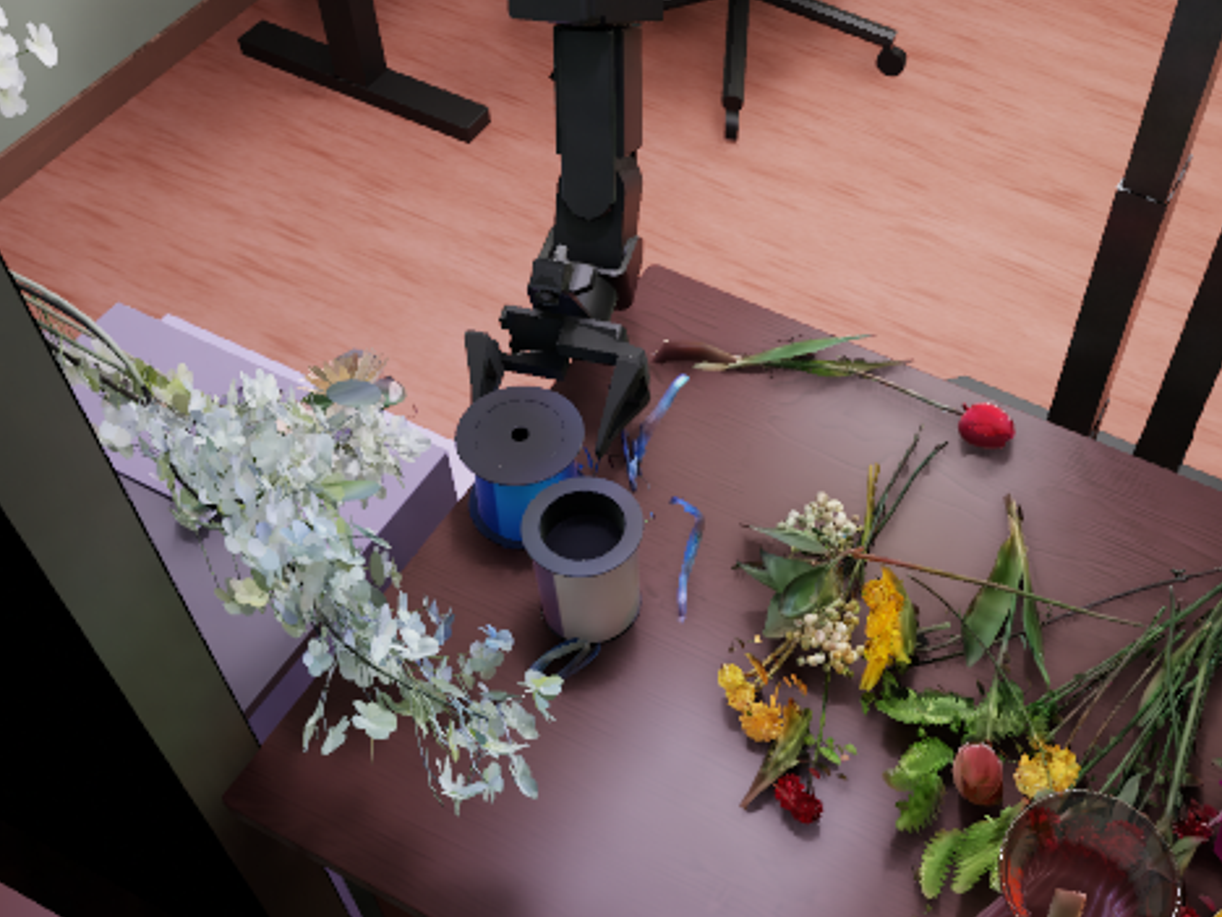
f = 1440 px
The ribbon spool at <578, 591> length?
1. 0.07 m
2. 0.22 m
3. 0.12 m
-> 3
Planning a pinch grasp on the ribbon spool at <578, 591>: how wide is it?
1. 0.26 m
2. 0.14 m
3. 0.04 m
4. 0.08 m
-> 4
